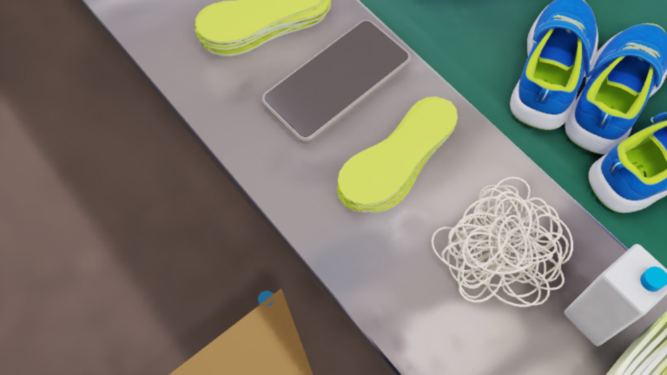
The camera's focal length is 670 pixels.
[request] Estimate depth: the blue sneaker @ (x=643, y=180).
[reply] It's 25.0 inches away.
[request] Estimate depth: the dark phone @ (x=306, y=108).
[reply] It's 27.9 inches away.
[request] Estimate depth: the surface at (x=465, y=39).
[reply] It's 30.9 inches away.
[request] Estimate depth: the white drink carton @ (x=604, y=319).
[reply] It's 21.8 inches away.
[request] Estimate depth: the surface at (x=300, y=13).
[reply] It's 29.4 inches away.
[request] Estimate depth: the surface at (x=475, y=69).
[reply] It's 30.1 inches away.
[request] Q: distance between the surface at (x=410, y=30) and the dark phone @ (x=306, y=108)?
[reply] That's roughly 7.0 inches.
